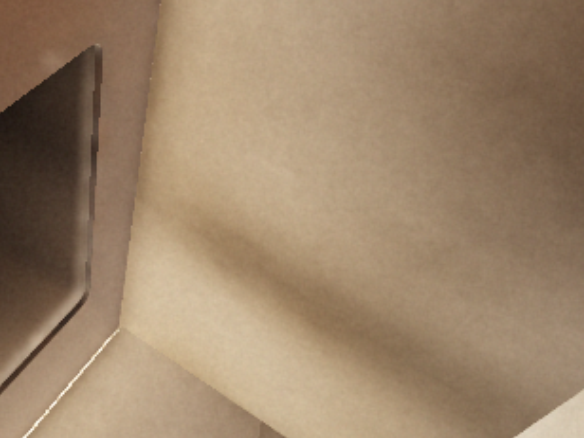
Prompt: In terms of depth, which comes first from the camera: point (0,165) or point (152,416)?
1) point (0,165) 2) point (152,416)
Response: 1

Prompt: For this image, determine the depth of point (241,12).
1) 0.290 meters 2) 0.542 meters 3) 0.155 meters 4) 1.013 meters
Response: 1

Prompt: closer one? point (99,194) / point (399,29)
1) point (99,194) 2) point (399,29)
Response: 2

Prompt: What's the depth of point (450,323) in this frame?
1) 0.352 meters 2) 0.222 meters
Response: 1

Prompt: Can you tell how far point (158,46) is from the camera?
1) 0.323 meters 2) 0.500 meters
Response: 1

